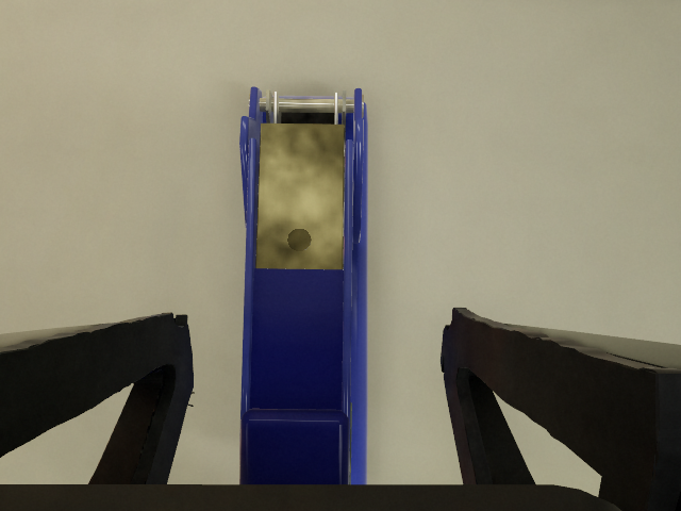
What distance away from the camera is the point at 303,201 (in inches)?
4.04

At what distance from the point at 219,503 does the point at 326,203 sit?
84 millimetres

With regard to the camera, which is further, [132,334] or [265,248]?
[265,248]

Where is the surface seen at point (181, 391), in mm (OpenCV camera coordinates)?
(-31, 26, 95)

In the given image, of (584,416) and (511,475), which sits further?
(511,475)

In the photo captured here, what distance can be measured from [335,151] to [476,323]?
48mm

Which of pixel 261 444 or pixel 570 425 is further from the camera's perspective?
pixel 261 444

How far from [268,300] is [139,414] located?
3.1 centimetres

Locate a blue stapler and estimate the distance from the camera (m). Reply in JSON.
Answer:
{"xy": [282, 294], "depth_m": 0.100}

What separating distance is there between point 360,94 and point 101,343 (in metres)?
0.078

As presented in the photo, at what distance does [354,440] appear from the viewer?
0.449 ft

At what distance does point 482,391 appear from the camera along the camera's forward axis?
92mm

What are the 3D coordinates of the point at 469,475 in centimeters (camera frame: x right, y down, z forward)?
(2.2, 3.7, 8.2)

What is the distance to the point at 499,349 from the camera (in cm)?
6.7

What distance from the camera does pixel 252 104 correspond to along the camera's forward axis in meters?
0.112

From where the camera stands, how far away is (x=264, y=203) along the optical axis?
0.103 meters

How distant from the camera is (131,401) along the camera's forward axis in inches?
3.46

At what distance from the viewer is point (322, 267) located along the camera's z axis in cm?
10.1
